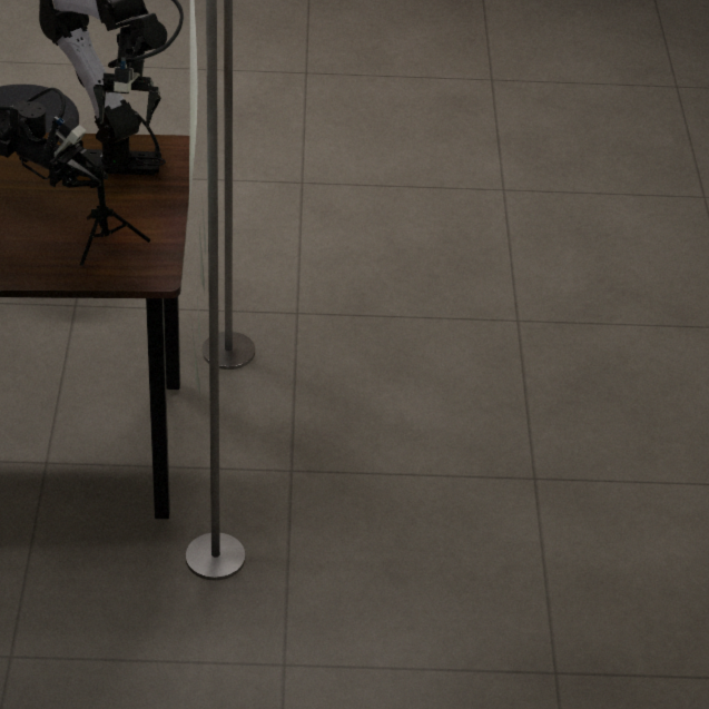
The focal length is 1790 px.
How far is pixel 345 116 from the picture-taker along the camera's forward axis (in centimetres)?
557.2

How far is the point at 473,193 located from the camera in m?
5.30

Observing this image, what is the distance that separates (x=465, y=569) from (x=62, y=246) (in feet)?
3.94

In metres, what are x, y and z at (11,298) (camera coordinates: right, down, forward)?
(-0.930, -0.151, 4.841)

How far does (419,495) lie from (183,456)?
59.1cm

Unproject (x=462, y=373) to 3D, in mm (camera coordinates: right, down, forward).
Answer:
(283, 50, 4697)

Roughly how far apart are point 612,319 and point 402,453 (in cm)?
80.0

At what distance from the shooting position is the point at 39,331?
474.7 centimetres

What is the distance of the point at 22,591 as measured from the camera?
407.3 centimetres

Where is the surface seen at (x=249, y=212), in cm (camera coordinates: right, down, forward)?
(-30.4, -41.3, 518.0)

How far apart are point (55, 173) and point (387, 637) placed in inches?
49.99

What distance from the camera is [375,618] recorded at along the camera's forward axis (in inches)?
159.92

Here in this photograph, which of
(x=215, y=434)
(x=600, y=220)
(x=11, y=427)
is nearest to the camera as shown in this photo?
(x=215, y=434)

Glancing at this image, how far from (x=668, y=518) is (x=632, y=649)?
1.410ft

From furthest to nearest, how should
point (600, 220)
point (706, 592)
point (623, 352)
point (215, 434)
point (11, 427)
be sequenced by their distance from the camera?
point (600, 220) → point (623, 352) → point (11, 427) → point (706, 592) → point (215, 434)

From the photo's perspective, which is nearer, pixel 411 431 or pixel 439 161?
pixel 411 431

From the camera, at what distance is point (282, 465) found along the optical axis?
4.41 metres

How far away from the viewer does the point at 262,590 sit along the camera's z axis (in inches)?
161.74

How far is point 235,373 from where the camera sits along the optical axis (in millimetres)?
4657

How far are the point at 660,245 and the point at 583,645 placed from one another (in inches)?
59.87

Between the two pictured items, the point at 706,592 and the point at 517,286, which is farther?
the point at 517,286

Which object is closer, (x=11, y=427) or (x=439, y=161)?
(x=11, y=427)

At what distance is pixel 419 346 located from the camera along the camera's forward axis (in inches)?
187.74
